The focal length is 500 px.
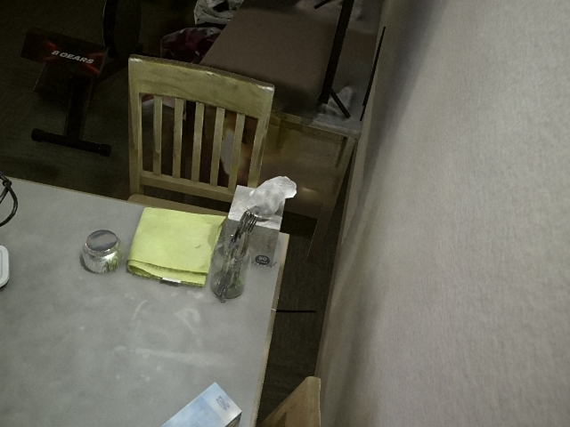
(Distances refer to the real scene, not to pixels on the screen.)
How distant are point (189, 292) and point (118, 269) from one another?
161mm

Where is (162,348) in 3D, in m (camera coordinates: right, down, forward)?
(-0.233, 0.257, 0.944)

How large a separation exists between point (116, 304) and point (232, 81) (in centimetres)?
71.9

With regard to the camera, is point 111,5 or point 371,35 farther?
point 111,5

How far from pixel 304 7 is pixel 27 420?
6.501ft

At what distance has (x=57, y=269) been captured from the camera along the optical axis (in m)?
1.03

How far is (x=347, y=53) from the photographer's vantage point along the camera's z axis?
2.00m

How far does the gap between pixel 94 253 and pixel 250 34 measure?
1.29 m

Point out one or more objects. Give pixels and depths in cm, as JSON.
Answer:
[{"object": "silver round jar", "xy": [118, 258], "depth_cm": 103.3}, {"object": "silver cylinder", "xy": [94, 244], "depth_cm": 101.5}, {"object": "yellow-green cloth", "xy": [183, 235], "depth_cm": 111.5}, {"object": "clear glass jar", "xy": [221, 276], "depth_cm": 97.3}, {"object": "wooden chair", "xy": [186, 78], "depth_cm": 141.8}]

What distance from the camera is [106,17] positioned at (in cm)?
246.5

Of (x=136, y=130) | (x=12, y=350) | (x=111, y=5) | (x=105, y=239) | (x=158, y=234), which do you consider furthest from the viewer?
(x=111, y=5)

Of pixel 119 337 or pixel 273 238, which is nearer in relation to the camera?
pixel 119 337

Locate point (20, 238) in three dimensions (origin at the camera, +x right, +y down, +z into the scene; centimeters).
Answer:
(-57.2, 5.5, 107.0)

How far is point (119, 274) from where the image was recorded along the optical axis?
3.430 feet

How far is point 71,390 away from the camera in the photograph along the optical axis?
86.3 cm

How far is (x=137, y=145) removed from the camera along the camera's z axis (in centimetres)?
152.6

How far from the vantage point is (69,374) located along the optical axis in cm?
88.2

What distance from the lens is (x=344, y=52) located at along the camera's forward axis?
2.00 meters
